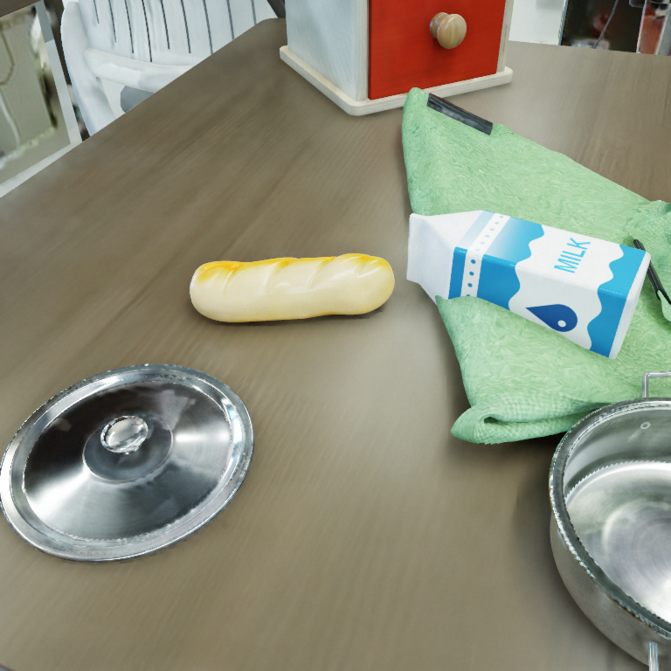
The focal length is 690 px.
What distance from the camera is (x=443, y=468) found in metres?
0.269

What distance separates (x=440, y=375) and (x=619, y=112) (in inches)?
12.71

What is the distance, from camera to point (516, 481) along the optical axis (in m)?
0.263

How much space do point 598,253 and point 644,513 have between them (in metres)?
0.110

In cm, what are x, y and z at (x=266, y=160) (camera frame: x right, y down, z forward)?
(-4.7, -11.9, 47.0)

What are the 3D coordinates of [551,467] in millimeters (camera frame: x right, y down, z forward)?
(72, 44, 230)

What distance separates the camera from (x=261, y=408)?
29.5 centimetres

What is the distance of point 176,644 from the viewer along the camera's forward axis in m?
0.219

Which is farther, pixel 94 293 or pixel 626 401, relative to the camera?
pixel 94 293

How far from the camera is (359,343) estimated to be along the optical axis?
0.325 metres

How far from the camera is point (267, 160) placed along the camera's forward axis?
47.0 cm

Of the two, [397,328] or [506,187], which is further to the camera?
[506,187]

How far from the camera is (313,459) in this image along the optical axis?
27.4cm

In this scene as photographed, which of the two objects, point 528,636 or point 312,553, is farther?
point 312,553

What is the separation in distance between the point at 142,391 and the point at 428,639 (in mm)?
157

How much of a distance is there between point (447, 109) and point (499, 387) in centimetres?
26.4

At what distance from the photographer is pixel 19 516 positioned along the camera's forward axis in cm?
25.2
